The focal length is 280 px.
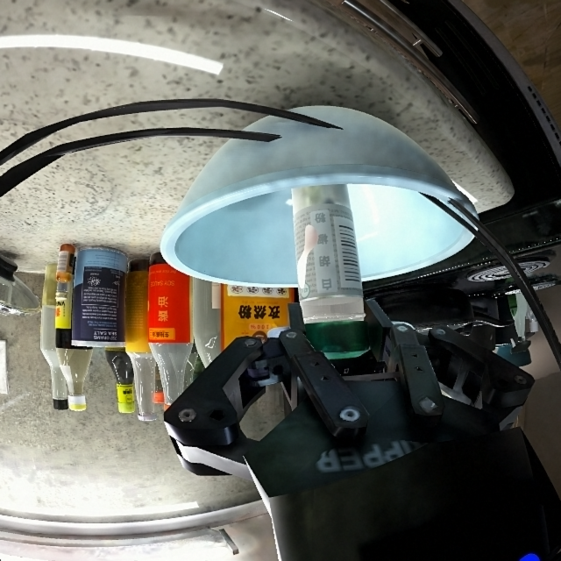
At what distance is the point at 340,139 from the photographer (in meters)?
0.088

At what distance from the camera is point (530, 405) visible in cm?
111.6

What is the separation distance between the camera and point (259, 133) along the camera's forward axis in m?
0.094

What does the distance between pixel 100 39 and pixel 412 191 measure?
0.207 metres

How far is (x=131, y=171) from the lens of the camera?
18.7 centimetres

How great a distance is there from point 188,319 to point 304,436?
34.5cm

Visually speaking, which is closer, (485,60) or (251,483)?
(485,60)

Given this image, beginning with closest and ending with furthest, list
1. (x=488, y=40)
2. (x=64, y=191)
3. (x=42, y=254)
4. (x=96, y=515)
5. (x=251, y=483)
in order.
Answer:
(x=64, y=191) → (x=488, y=40) → (x=42, y=254) → (x=96, y=515) → (x=251, y=483)

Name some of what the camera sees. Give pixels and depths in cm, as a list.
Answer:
- cylindrical container [103,269]: 33.8 cm
- bottle [175,321]: 37.0 cm

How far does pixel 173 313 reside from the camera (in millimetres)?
370

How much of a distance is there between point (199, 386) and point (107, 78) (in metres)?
0.153

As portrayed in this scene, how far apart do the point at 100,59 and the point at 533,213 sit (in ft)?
1.286

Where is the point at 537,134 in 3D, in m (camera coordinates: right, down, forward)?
(0.301, -0.171, 0.201)

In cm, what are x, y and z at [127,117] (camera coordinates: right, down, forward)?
(-9.1, -9.7, 13.2)

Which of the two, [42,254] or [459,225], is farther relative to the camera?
[42,254]

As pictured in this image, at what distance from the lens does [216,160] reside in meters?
0.111

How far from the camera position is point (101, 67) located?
0.300 feet

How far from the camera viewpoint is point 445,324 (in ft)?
1.355
